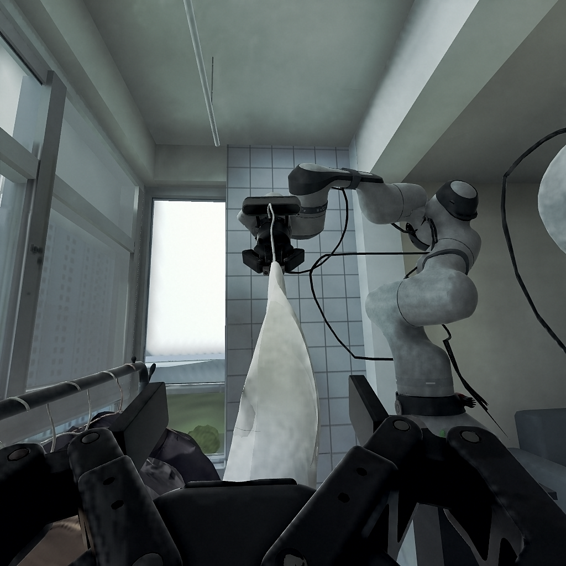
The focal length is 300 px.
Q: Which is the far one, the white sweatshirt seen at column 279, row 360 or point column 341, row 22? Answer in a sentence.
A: In this photo, of the white sweatshirt seen at column 279, row 360 and point column 341, row 22, the more distant one is point column 341, row 22.
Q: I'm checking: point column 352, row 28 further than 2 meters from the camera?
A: nope
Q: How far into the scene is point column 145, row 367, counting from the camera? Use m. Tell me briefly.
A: Point column 145, row 367 sits 0.78 meters from the camera.
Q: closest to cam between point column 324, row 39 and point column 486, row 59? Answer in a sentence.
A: Of point column 324, row 39 and point column 486, row 59, the one in front from the camera's view is point column 486, row 59.
